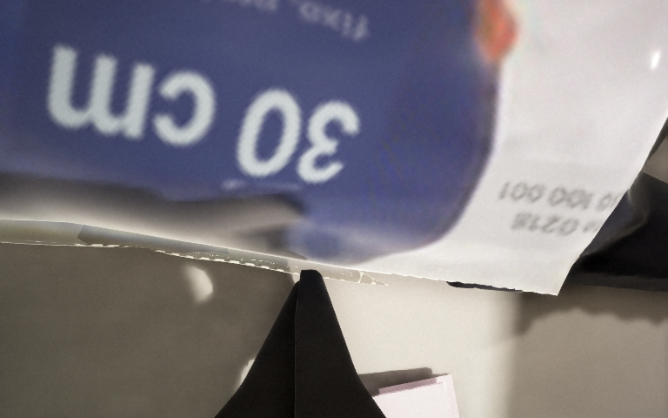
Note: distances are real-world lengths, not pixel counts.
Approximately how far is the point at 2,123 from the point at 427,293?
0.08 m

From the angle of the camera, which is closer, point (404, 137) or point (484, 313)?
point (404, 137)

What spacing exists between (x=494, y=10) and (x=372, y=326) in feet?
0.22

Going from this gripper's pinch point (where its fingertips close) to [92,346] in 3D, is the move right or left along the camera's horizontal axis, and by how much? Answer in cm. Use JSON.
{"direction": "left", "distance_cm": 4.3}

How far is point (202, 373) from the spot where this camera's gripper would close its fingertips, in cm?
2.9

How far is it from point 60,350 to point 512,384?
9.0 centimetres

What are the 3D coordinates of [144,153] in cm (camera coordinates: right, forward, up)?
(-2.5, 8.5, 0.7)

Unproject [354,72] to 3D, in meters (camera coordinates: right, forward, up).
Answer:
(0.003, 0.082, 0.018)

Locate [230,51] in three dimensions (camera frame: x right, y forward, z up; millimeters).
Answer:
(-13, 79, 20)

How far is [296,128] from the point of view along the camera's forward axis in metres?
0.08

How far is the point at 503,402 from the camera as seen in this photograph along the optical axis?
5.06 inches

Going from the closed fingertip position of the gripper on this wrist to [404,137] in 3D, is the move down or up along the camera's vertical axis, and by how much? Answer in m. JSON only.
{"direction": "up", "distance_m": 0.026}

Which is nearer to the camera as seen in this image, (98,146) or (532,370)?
(98,146)

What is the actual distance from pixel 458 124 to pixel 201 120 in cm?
3.4

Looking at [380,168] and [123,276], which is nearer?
[380,168]

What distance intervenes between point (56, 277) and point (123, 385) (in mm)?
25

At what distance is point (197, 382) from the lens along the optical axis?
0.418ft

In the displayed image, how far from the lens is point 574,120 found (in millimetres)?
86

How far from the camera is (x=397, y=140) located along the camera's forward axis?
8.6 centimetres

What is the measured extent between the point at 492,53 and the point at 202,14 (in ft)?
0.12

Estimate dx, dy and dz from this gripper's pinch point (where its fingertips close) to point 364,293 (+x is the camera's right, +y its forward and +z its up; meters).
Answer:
(0.011, 0.008, 0.000)

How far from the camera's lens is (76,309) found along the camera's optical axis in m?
0.12

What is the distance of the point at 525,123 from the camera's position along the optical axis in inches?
3.38

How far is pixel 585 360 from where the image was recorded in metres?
0.13

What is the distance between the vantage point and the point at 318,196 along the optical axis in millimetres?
93
